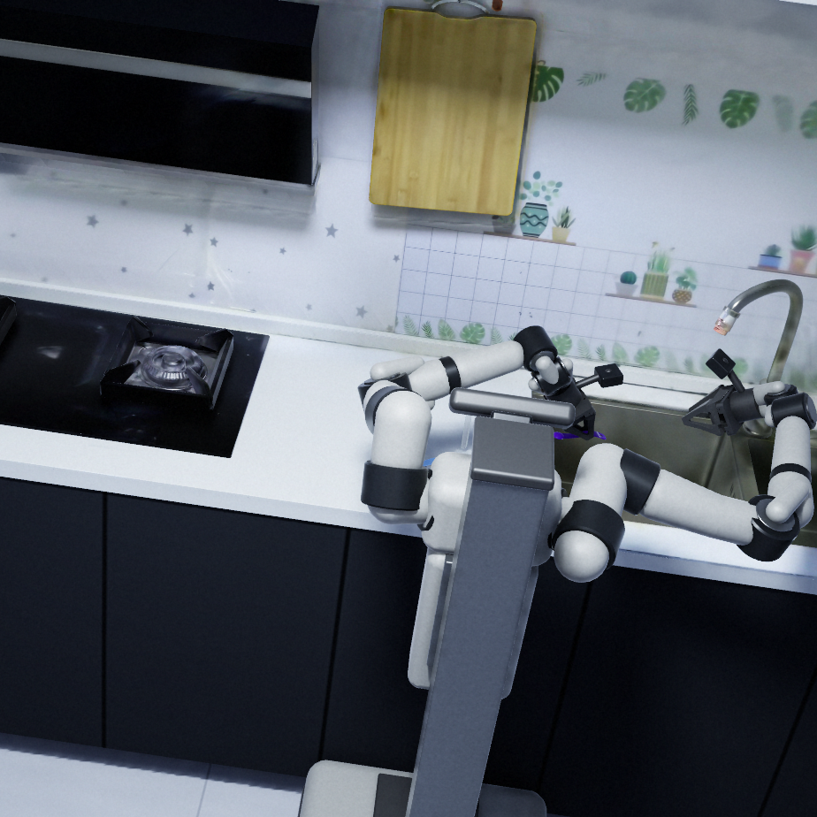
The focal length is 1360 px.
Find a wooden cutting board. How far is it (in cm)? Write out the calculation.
Location: (434, 139)
Opposite edges: (376, 98), (525, 111)
Size in pixels = √((525 − 376)² + (111 − 98)²) = 150 px
Actual size ≈ 27.0 cm
Depth = focal length × actual size / size in pixels = 1360 × 27.0 / 150 = 244.8 cm
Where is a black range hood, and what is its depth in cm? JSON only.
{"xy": [55, 118], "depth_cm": 244.7}
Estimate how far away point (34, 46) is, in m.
2.262
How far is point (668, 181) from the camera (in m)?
2.570
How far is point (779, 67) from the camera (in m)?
2.426
